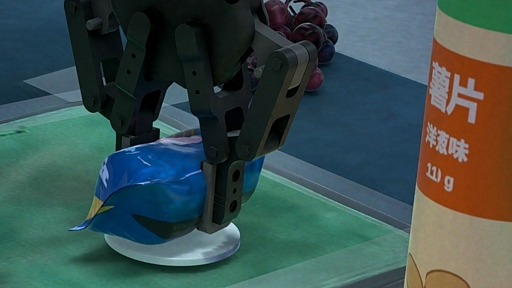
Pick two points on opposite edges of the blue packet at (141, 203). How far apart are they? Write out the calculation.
Actual size: about 4.8 cm
Endpoints: (124, 148), (155, 244)
Apparent size = sqrt((155 - 124)^2 + (244 - 148)^2) = 101 px
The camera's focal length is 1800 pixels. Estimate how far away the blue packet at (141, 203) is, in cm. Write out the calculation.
Depth = focal length * actual size / apparent size = 1800 * 4.8 / 101 = 85.5 cm
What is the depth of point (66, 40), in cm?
122.5
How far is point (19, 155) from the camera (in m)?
1.003
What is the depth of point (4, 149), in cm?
101.1
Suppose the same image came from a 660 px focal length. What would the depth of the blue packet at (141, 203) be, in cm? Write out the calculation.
Depth = focal length * actual size / apparent size = 660 * 4.8 / 101 = 31.4 cm
